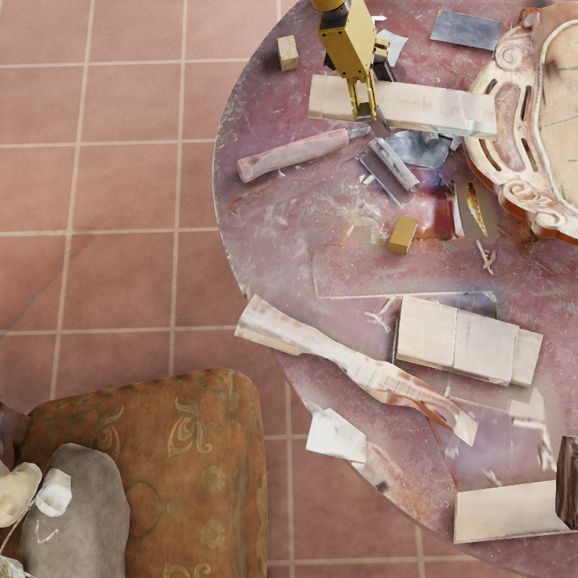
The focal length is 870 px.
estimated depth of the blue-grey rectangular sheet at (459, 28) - 5.1 ft
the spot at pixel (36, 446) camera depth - 5.8 ft
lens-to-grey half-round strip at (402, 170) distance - 4.6 ft
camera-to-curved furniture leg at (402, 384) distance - 4.1 ft
